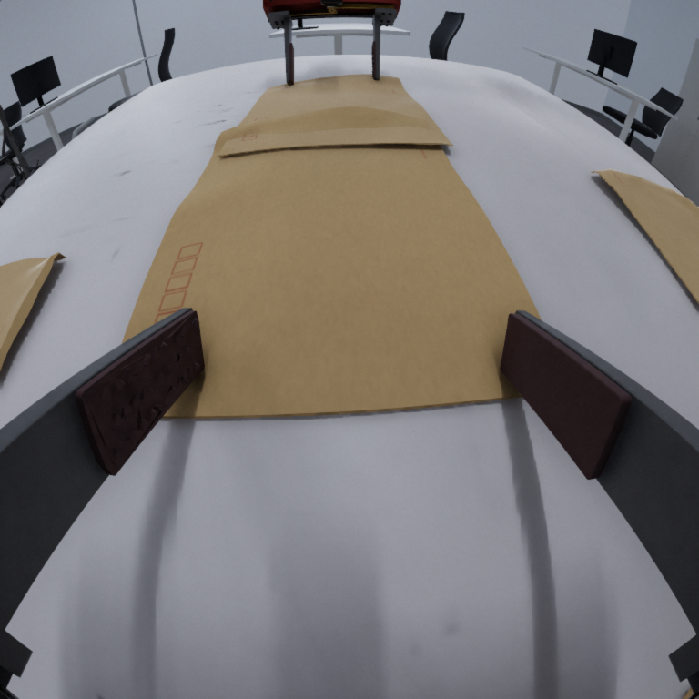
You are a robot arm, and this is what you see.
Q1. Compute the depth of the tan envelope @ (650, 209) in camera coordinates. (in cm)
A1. Maybe 17.5 cm.

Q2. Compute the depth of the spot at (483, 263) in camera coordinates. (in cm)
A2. Maybe 13.3 cm.

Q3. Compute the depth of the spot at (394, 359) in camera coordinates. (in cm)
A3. Maybe 10.7 cm.

